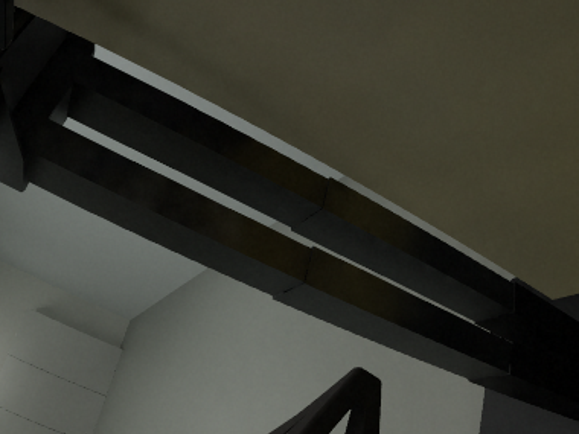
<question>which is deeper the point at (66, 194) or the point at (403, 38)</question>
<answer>the point at (66, 194)</answer>
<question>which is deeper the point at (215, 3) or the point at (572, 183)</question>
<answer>the point at (572, 183)</answer>
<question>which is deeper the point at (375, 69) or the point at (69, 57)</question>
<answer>the point at (69, 57)</answer>
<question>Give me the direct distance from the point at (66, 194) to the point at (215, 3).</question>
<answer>14.9 inches</answer>
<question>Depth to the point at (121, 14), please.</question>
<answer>6.6 inches</answer>
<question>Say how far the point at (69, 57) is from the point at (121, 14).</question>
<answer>13.9 inches</answer>
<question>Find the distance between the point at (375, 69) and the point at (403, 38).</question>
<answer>0.7 inches</answer>
